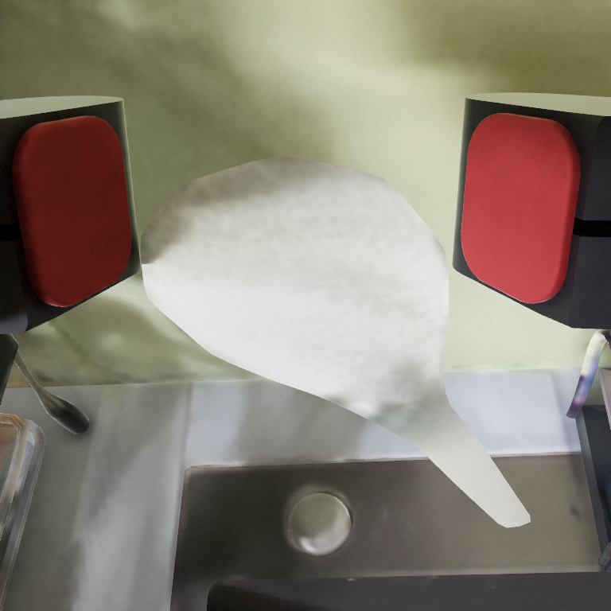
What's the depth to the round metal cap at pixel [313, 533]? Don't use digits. four hundred seventeen millimetres
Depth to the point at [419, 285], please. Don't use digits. one hundred sixty-three millimetres
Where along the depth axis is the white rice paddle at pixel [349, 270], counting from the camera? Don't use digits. one hundred sixty-one millimetres
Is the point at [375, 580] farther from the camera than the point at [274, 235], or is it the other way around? the point at [375, 580]
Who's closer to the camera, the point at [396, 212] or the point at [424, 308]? the point at [396, 212]
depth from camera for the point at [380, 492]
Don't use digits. four hundred thirty-two millimetres
